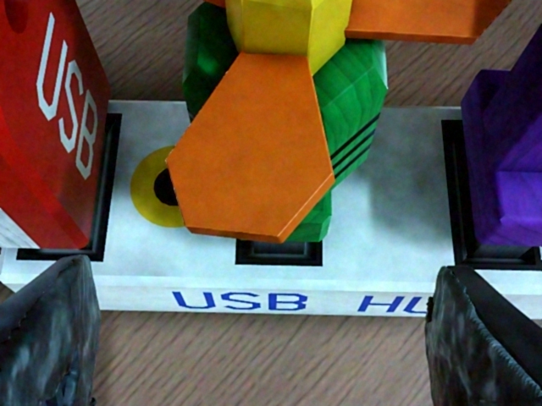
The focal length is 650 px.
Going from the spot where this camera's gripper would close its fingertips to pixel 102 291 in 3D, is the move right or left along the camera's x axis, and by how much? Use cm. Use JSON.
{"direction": "left", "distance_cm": 4.3}

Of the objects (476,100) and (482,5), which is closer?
(482,5)

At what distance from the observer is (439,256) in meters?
0.16

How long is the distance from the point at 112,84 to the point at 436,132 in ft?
0.36

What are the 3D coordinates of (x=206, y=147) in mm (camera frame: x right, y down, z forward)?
(-10, -8, 98)

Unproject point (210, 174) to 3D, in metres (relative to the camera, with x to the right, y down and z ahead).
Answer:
(-0.009, -0.004, 0.096)

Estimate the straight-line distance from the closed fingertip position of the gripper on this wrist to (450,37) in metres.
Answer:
0.05

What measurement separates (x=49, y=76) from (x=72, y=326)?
59 millimetres

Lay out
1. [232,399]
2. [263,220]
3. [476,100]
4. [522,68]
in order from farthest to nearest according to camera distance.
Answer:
[232,399]
[476,100]
[522,68]
[263,220]

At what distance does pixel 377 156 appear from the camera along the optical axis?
0.17 metres

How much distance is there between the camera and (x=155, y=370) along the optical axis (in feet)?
0.60

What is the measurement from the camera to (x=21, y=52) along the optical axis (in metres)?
0.11

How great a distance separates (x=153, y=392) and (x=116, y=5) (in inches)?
5.34

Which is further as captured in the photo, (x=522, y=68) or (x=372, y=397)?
(x=372, y=397)

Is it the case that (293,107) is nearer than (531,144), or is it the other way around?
(293,107)

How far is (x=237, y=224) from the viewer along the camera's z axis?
0.301 ft

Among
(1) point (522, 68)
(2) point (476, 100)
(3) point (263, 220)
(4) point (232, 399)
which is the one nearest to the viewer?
(3) point (263, 220)

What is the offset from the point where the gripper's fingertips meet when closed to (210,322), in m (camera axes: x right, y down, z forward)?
(-0.016, 0.020, 0.090)

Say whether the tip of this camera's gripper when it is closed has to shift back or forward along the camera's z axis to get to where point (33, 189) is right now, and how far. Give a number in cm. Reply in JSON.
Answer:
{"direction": "forward", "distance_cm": 2.2}

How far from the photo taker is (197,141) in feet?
0.33

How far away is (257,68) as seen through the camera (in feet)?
0.34

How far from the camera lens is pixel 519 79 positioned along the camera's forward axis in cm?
12.8

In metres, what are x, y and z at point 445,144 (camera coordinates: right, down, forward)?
(0.047, -0.016, 0.176)

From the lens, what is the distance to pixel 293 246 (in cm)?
16.3

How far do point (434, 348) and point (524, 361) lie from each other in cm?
2.5

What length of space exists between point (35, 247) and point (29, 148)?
0.141ft

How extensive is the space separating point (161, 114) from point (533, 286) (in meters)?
0.11
